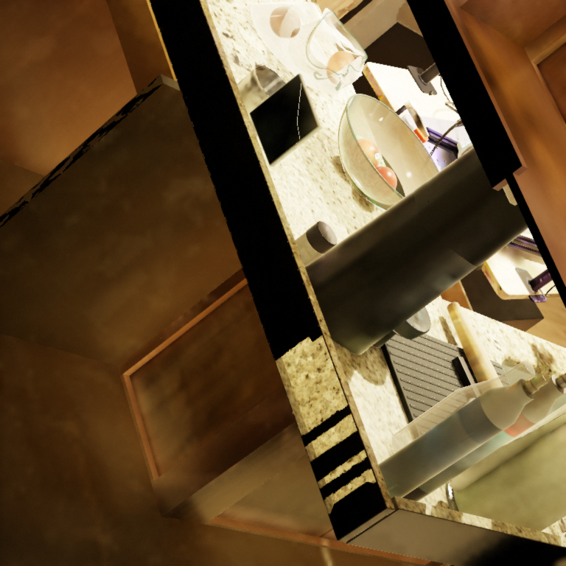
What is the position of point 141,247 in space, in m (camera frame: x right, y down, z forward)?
(-0.292, -0.072, 3.540)

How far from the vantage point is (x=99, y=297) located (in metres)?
3.645

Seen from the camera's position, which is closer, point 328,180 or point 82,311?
point 328,180

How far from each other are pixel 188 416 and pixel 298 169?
0.740 metres

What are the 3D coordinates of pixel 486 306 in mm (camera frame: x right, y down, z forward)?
(536, 61, 4515)

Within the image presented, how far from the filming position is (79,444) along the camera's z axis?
3630mm

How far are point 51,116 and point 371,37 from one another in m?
1.457

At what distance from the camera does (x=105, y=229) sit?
11.312ft

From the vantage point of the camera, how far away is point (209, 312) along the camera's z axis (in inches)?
148.66

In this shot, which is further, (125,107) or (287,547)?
(287,547)

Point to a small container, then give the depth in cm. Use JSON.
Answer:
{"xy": [315, 245], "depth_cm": 285.2}

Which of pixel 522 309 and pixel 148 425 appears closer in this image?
pixel 148 425

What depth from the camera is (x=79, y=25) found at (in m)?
3.735

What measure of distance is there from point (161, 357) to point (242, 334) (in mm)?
242

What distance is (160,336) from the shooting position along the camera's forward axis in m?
3.832

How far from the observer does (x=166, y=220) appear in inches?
137.27

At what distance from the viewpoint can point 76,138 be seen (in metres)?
4.052

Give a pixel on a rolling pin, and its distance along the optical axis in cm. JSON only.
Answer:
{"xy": [470, 343], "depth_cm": 329.8}

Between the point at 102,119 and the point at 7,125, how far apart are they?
0.745 feet
